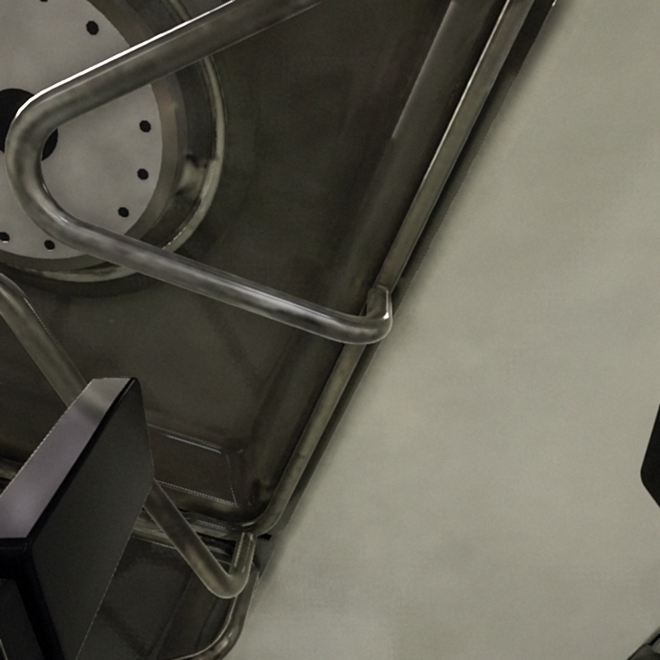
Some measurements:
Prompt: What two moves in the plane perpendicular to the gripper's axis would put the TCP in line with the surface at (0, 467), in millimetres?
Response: Left by 120 mm, down by 64 mm

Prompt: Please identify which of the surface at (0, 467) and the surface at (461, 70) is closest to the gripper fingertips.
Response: The surface at (461, 70)

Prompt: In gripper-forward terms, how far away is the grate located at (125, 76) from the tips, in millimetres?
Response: ~24 mm

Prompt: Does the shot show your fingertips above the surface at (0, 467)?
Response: Yes

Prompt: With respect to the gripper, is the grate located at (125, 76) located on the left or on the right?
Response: Left

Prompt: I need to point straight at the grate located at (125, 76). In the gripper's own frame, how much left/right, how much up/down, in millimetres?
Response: Left by 50 mm, up by 54 mm

